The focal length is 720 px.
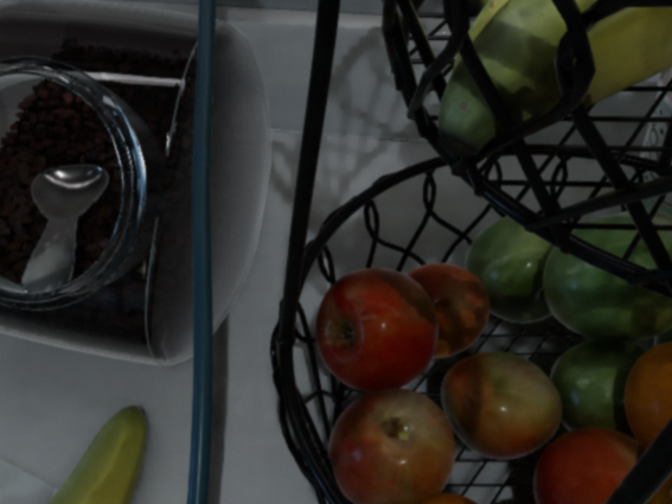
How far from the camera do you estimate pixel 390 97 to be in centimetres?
58.8

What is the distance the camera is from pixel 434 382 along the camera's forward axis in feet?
1.497

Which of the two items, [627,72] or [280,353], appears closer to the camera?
[627,72]

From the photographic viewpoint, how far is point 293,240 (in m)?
0.297

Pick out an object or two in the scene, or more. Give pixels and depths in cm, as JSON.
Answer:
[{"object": "mottled apple", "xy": [494, 389], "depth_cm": 37.2}, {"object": "red apple", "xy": [394, 331], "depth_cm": 36.4}]

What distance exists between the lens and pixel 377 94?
587 millimetres

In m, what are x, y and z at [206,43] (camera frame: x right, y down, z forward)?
(-0.062, -0.100, 0.342)

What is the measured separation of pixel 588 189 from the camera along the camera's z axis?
1.910 ft

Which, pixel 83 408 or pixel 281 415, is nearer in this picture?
pixel 281 415

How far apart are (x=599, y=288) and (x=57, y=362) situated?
0.328 meters

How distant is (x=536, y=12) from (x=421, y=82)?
3.2 centimetres

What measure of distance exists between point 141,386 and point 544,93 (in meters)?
0.351

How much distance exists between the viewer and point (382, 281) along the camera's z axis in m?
0.376

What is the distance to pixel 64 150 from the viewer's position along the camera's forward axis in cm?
43.7

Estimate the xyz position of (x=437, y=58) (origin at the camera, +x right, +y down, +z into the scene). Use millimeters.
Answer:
(23, -43, 163)

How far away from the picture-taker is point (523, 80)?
160mm

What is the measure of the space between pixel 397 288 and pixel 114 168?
0.194 m

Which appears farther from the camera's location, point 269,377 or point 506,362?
point 269,377
